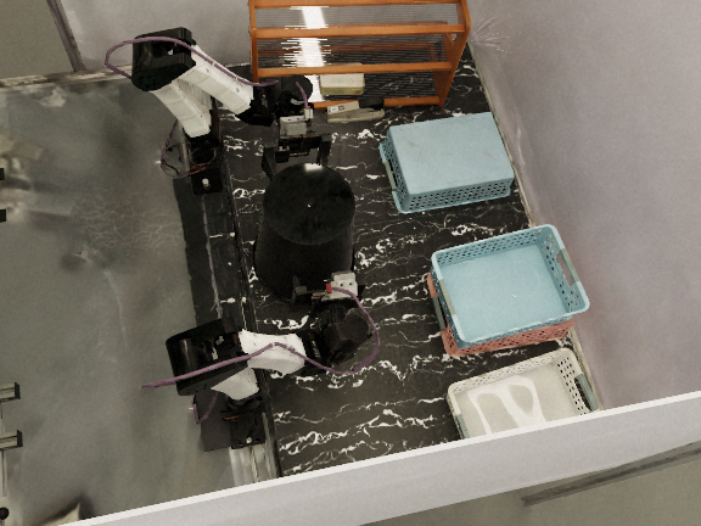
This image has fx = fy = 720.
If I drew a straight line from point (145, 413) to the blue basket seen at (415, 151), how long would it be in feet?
2.8
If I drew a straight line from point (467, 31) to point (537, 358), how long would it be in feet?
2.4
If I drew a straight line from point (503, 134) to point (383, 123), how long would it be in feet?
1.0
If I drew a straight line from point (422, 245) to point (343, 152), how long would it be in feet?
1.0
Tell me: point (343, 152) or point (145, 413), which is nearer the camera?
point (145, 413)
